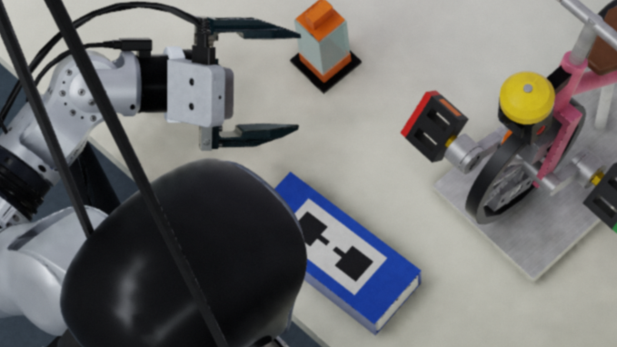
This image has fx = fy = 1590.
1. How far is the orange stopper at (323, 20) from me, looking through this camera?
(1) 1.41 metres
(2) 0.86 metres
1
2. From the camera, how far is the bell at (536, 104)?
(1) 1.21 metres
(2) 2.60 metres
1
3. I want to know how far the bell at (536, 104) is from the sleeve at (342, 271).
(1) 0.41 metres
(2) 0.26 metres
2
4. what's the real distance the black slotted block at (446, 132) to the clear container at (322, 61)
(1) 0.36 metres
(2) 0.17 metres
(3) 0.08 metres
2
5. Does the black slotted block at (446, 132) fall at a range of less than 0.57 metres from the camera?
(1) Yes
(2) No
2
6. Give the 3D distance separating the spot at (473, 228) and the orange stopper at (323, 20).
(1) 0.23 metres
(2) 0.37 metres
1
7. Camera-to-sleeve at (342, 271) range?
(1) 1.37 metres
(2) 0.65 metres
1
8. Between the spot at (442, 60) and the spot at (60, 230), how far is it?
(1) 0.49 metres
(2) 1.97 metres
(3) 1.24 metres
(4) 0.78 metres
1
